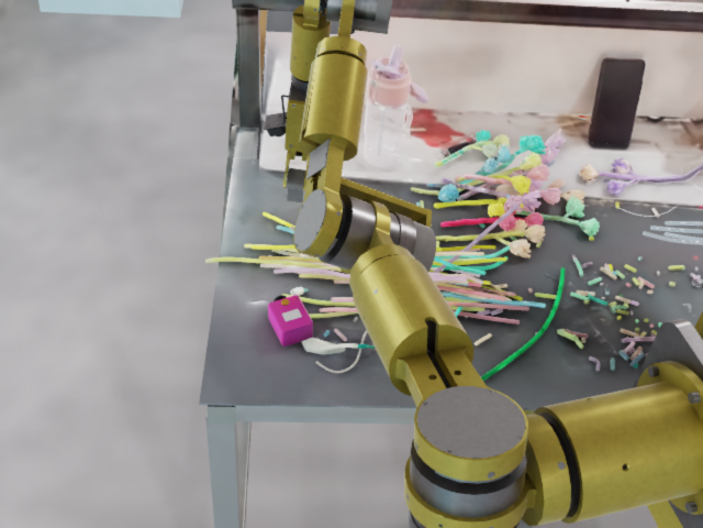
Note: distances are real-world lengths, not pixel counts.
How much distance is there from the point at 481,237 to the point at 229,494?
0.570 meters

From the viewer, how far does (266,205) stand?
1602 mm

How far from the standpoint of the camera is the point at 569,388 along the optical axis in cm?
137.0

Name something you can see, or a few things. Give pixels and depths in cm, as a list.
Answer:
- long green stem (517, 353): 140.1 cm
- black phone (618, 96): 171.9 cm
- light blue stick (508, 303): 145.3 cm
- clear water bottle (379, 143): 163.1 cm
- flower sprig (536, 237): 155.8 cm

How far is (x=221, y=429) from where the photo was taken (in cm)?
137.5

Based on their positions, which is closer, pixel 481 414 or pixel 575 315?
pixel 481 414

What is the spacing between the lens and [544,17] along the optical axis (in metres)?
1.588

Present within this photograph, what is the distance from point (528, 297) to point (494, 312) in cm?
7.2

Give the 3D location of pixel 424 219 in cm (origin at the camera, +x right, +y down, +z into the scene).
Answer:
(8.4, -5.1, 109.4)

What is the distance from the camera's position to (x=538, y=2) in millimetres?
1573

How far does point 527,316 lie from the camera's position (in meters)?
1.464

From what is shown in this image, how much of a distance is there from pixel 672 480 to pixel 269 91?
120.3 centimetres

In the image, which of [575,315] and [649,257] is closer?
[575,315]

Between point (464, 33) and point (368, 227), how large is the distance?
0.768m

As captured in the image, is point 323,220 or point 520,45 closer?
point 323,220

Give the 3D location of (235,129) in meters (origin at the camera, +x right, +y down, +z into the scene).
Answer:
(-0.213, -0.248, 1.749)

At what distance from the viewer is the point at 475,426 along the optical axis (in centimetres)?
77.5

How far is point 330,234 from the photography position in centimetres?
100.1
